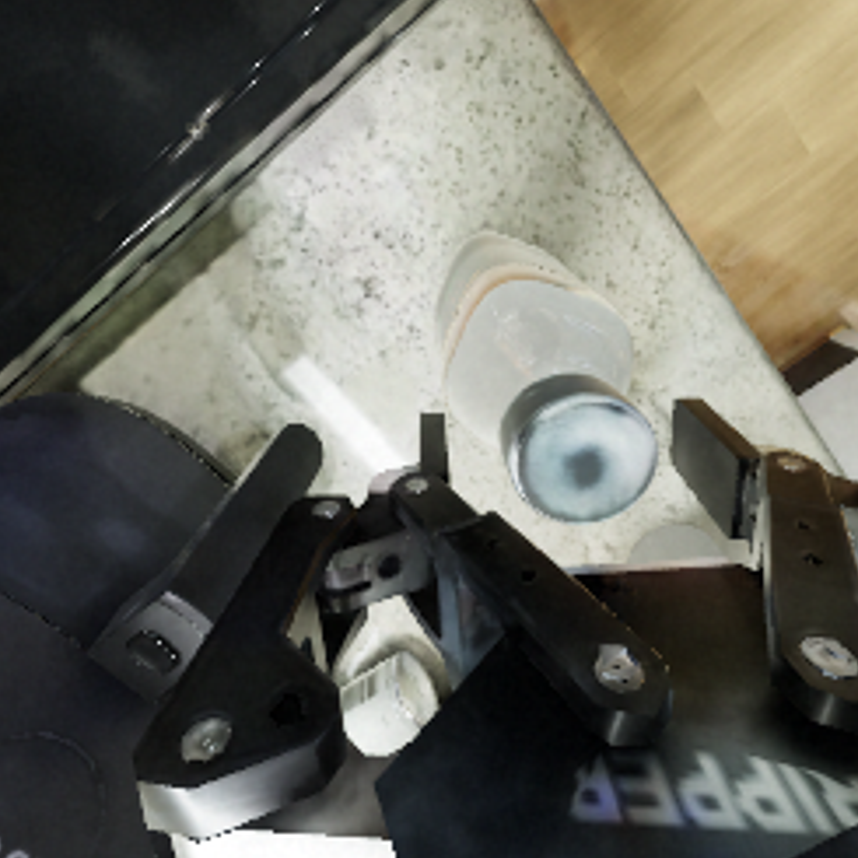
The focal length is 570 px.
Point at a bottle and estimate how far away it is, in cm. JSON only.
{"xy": [492, 355], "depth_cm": 18.1}
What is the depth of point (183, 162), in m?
0.26
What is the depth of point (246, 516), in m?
0.26
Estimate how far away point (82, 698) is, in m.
0.21
